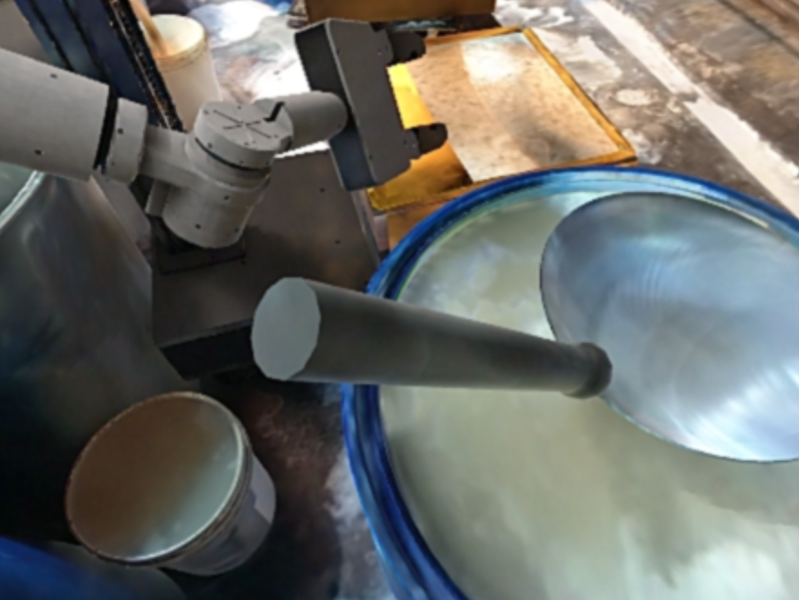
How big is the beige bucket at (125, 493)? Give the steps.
Real size ~ 41.3 cm
Opposite edges: (70, 472), (275, 490)
Size in pixels = sqrt((275 - 70)**2 + (490 - 472)**2) = 206 px
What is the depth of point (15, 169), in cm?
120.0
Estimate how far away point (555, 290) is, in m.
0.487
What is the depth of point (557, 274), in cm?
50.0
